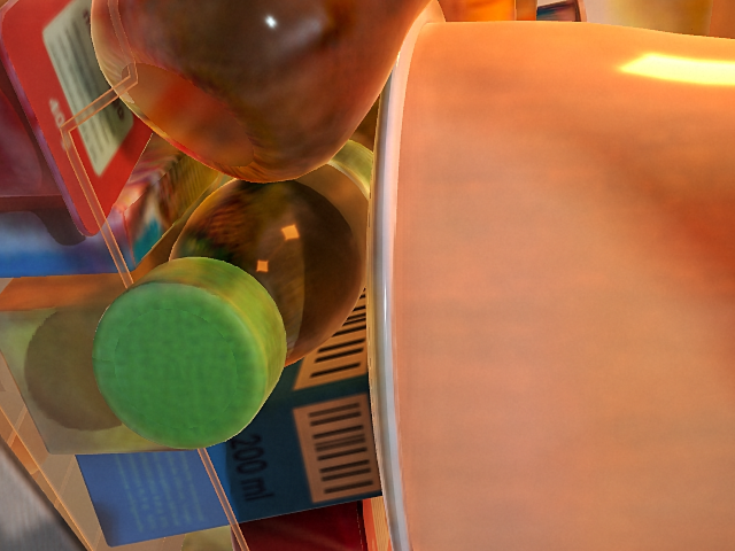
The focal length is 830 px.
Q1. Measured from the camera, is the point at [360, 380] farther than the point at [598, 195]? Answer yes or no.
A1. Yes.

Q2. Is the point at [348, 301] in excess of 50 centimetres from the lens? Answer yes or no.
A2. No.

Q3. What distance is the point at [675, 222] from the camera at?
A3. The point at [675, 222] lies at roughly 14.8 centimetres from the camera.

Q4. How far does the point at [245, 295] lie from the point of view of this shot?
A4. From the viewpoint of this photo, the point at [245, 295] is 13.9 centimetres away.

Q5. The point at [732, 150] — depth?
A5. The camera is separated from the point at [732, 150] by 15.4 centimetres.

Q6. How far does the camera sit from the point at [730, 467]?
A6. Relative to the camera, the point at [730, 467] sits at a depth of 14.7 centimetres.

